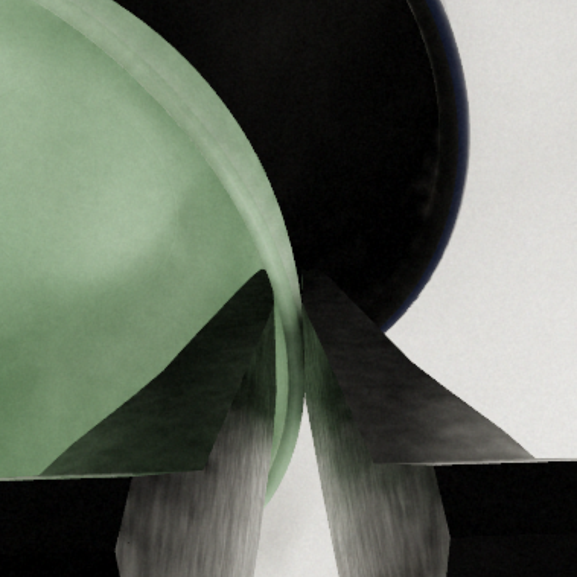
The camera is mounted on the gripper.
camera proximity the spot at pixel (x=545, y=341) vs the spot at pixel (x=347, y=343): the spot at pixel (x=347, y=343)
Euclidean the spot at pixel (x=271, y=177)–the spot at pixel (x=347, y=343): 7.3 inches
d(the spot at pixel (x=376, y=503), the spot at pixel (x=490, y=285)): 8.8 inches
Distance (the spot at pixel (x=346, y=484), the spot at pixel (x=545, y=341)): 8.8 inches
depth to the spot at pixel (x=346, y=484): 3.6 inches
